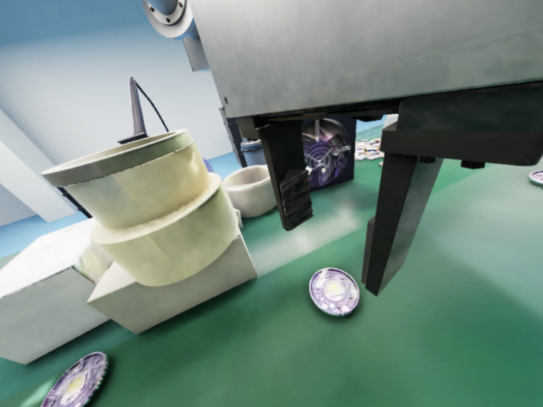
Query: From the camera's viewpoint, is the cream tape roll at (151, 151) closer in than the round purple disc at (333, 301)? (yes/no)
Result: yes
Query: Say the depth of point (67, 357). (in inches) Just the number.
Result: 6.5
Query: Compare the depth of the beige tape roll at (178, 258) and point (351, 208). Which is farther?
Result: point (351, 208)
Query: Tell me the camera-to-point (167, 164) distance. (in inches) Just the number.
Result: 4.4
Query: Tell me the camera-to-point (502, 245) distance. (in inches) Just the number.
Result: 6.3
